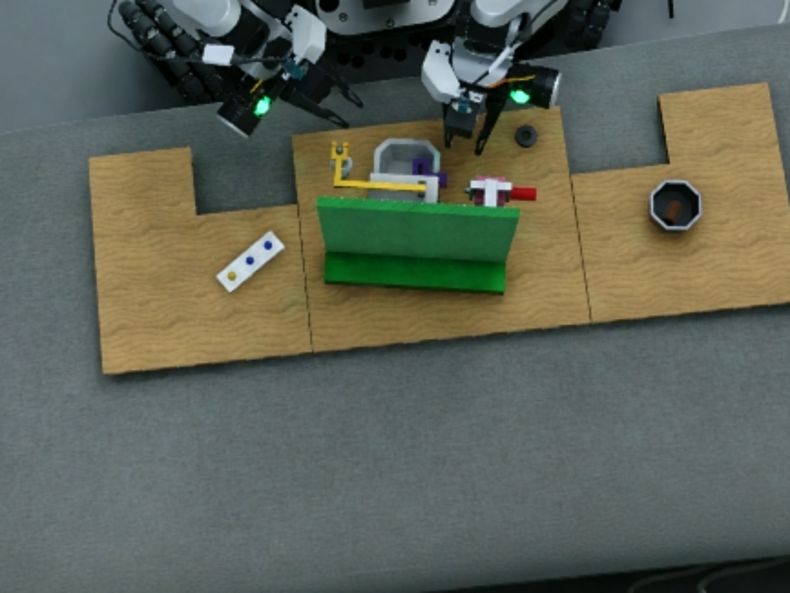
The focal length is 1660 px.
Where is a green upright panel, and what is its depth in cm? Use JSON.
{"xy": [436, 252], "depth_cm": 176.4}
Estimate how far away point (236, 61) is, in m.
1.529
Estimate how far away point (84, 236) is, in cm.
188.2
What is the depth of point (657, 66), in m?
1.900
